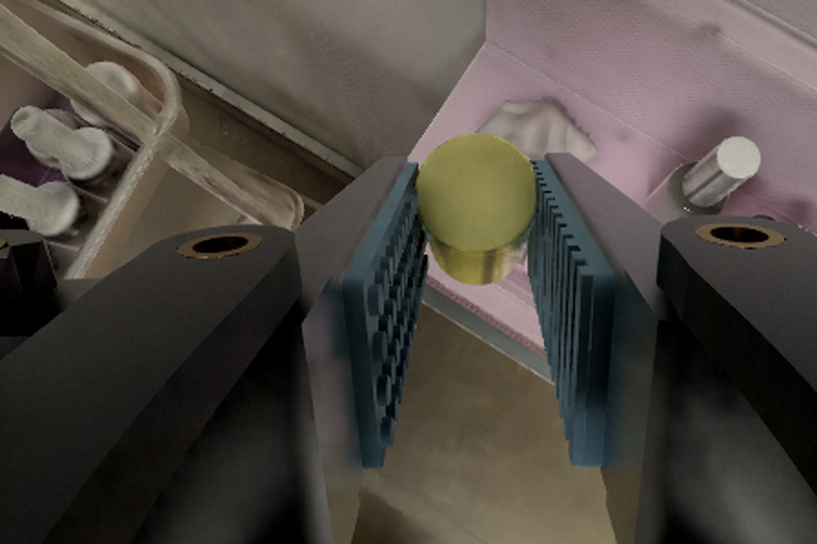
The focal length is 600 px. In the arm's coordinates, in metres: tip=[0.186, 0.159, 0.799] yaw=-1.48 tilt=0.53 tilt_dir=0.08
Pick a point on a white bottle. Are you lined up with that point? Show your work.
White bottle: pixel (86, 162)
Spot straight below the gripper: (477, 353)
Gap right in the picture ≈ -0.223 m
Gap up in the picture ≈ 0.095 m
Picture right, in the arm's axes = (cos(yaw), sin(yaw)) = (cos(-1.48), sin(-1.48)) = (0.091, -0.996)
Picture up, in the arm's axes = (-sin(yaw), cos(yaw)) = (0.996, 0.091)
Move = gap right · picture right + gap up · picture up = -0.223 · (0.091, -0.996) + 0.095 · (0.996, 0.091) = (0.074, 0.231) m
Goal = tip + move = (0.186, 0.159) + (0.074, 0.231) = (0.260, 0.390) m
Length of the move = √(0.074² + 0.231²) = 0.243 m
Lined up (within 0.02 m)? 0.243 ≥ 0.02, so no
